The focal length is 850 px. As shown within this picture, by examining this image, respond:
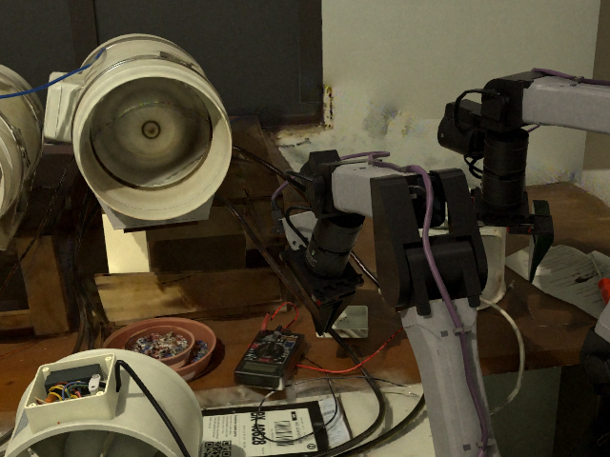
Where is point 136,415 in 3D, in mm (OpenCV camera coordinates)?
(-168, 187, 848)

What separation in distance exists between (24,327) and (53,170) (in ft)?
1.077

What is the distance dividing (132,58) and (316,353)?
0.503 meters

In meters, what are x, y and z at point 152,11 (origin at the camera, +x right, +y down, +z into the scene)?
(-0.309, -0.438, 1.717)

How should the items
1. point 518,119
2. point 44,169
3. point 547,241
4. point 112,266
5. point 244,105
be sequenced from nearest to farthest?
point 518,119
point 547,241
point 112,266
point 44,169
point 244,105

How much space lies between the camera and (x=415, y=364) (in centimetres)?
123.3

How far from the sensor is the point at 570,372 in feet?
6.924

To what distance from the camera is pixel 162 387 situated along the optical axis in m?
0.920

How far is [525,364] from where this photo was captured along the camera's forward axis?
126.3 cm

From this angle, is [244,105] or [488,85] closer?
[488,85]

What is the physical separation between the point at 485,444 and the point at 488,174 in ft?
1.556

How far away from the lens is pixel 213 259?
1.601 meters

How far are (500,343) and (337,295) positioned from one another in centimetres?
31.0

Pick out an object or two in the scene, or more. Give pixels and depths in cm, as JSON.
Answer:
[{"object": "large white duct fan", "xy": [141, 171], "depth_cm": 120.8}, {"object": "thick black cables", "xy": [375, 443], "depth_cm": 109.7}, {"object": "black multimeter", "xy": [282, 349], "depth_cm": 122.8}]

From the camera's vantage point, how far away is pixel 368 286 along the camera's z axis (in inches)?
58.22

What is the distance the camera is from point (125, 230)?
119.6cm

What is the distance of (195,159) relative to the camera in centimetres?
120.7

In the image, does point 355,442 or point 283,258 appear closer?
point 355,442
